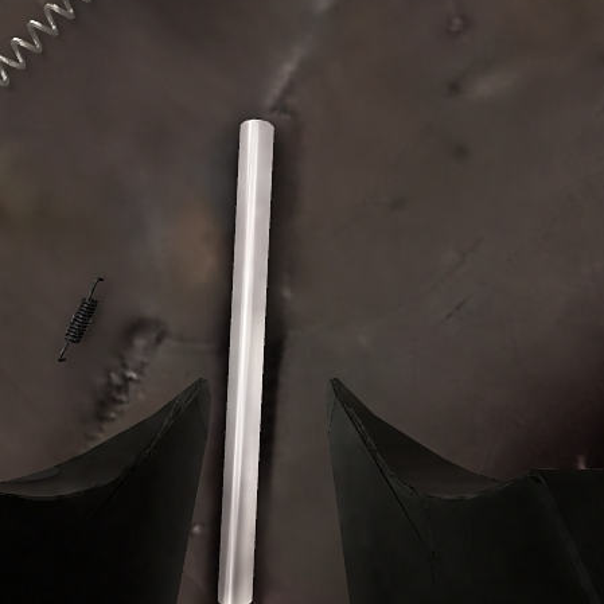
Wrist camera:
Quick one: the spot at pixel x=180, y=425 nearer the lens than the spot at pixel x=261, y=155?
yes
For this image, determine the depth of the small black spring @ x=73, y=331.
0.198 m
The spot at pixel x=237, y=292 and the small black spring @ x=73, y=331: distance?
0.077 m
